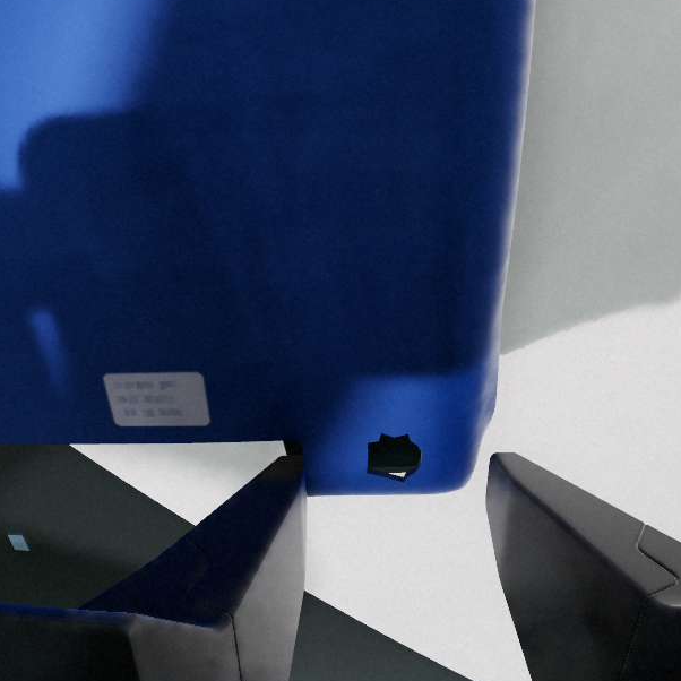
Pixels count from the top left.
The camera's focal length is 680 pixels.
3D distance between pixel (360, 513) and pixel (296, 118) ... 0.11 m
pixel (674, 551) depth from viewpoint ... 0.07 m
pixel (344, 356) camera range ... 0.09 m
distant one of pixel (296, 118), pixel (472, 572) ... Pixel (472, 572)
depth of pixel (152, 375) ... 0.09 m
